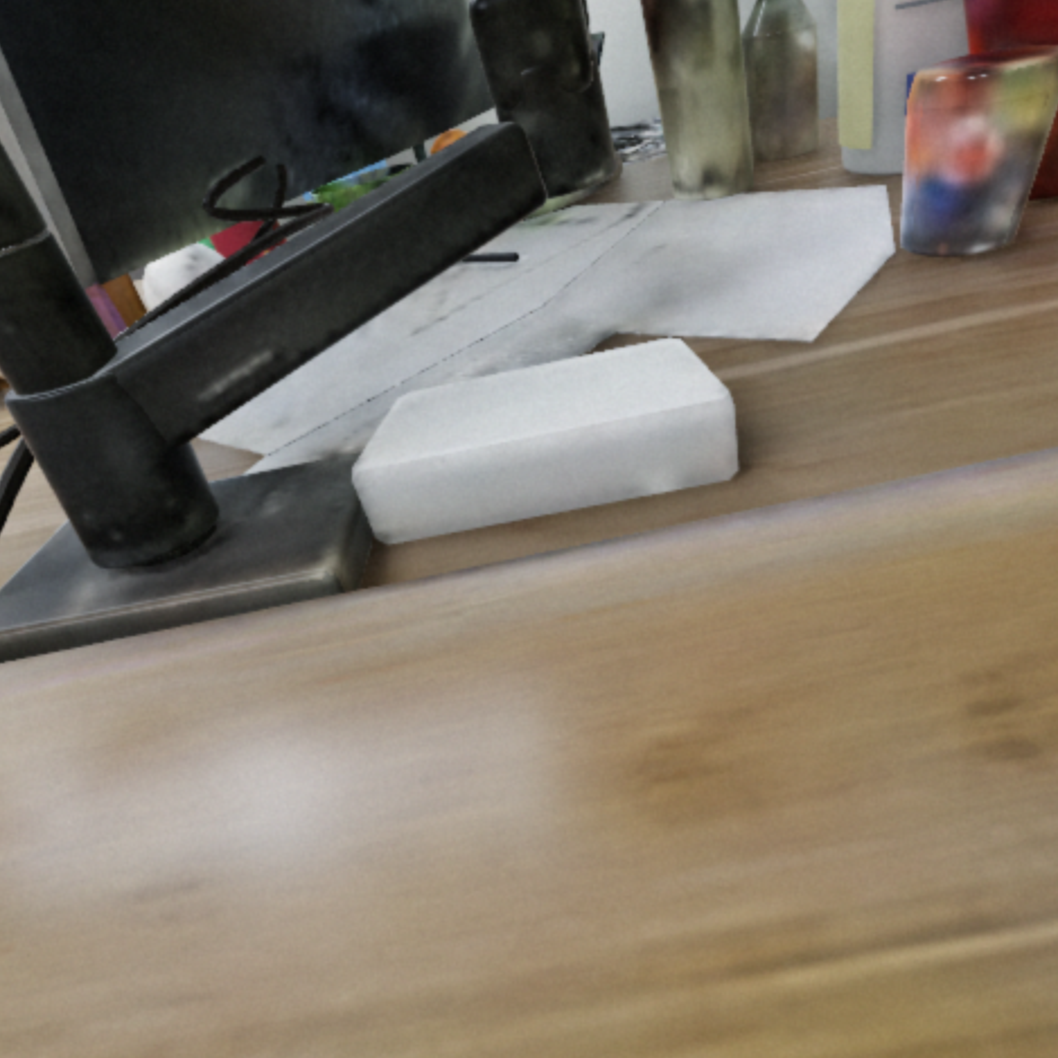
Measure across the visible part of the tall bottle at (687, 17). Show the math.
Real span ≈ 7.2 cm
Opposite edges: (642, 21), (739, 13)
Apparent span = √((739 − 642)² + (21 − 13)²) = 97 px
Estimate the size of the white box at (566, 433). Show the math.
Real span ≈ 14.7 cm
Opposite edges: (352, 475), (732, 402)
Apparent span = √((732 − 352)² + (475 − 402)²) = 387 px
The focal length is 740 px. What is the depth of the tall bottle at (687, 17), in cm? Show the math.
Depth = focal length × real span / apparent span = 740 × 7.2 / 97 = 54.9 cm
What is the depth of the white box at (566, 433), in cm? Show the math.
Depth = focal length × real span / apparent span = 740 × 14.7 / 387 = 28.1 cm
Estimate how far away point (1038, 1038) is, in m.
0.103
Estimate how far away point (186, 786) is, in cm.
17.2
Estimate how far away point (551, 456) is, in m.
0.287
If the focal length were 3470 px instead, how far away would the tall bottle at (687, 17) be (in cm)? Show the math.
Depth = focal length × real span / apparent span = 3470 × 7.2 / 97 = 257.6 cm
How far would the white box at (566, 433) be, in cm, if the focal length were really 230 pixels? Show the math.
Depth = focal length × real span / apparent span = 230 × 14.7 / 387 = 8.7 cm
